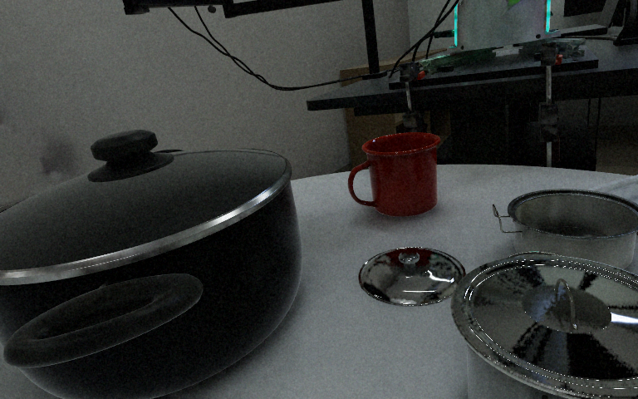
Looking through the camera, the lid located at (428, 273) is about 12.9 inches away.
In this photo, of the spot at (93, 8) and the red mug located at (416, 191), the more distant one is the spot at (93, 8).
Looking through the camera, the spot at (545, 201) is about 14.8 inches away.
